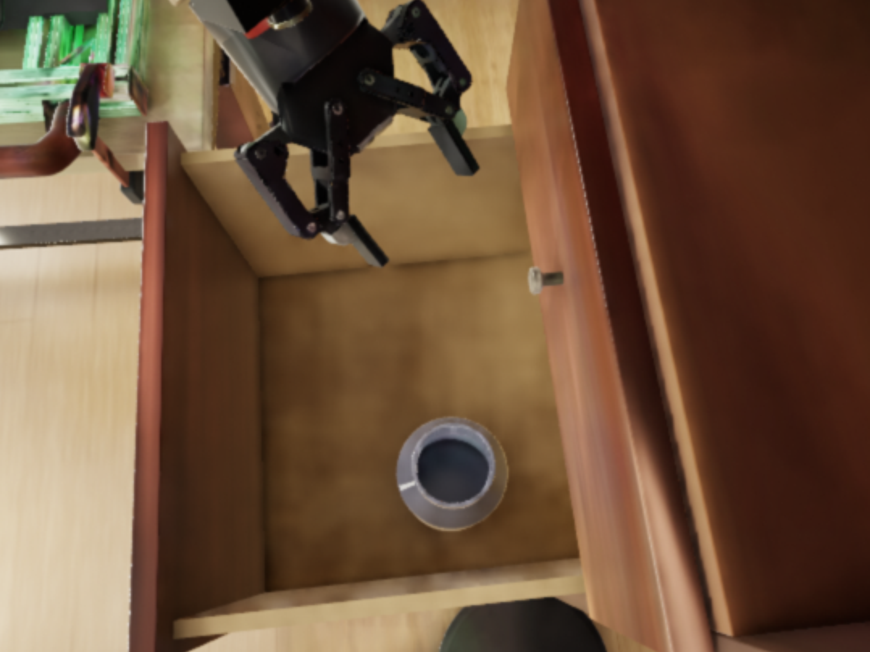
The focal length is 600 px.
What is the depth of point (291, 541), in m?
0.549
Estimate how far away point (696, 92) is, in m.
0.263
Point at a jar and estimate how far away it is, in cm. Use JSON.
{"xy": [457, 488], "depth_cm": 55.8}
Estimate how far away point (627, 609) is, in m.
0.259
